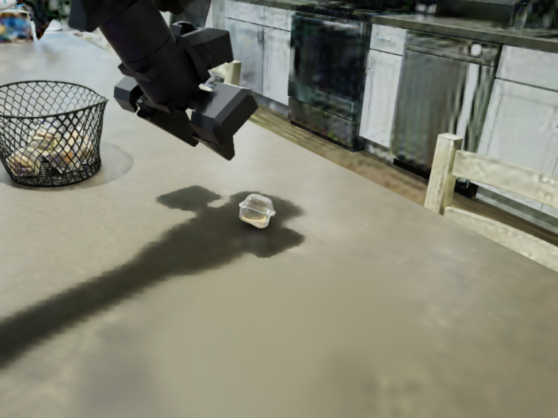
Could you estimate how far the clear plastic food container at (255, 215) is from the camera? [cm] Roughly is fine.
57 cm
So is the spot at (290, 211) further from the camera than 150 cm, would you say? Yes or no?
no
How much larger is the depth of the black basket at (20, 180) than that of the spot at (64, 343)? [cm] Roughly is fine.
26 cm
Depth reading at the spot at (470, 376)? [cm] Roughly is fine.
38 cm
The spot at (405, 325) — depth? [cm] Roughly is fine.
43 cm
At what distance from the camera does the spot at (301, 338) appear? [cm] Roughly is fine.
41 cm
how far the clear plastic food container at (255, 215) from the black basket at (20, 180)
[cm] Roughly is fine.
34 cm
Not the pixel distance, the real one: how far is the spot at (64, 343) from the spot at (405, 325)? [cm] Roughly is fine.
29 cm
